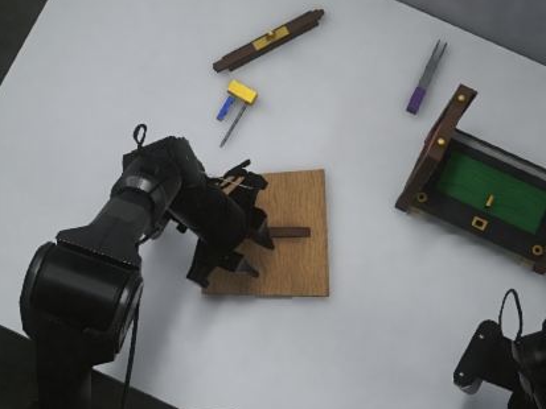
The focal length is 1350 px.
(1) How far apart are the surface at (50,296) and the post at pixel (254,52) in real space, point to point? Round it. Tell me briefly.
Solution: 0.6 m
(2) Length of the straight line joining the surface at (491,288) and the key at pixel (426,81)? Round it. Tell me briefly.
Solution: Straight line: 0.3 m.
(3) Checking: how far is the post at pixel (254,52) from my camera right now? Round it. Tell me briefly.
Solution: Its depth is about 1.7 m.
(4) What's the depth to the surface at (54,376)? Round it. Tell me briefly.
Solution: Somewhere near 1.2 m.
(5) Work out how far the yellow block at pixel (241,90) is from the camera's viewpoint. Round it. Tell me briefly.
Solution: Its depth is about 1.7 m.
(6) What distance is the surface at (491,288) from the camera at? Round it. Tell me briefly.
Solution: I'd estimate 1.7 m.
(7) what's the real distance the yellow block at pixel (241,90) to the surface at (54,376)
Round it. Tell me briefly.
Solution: roughly 0.6 m
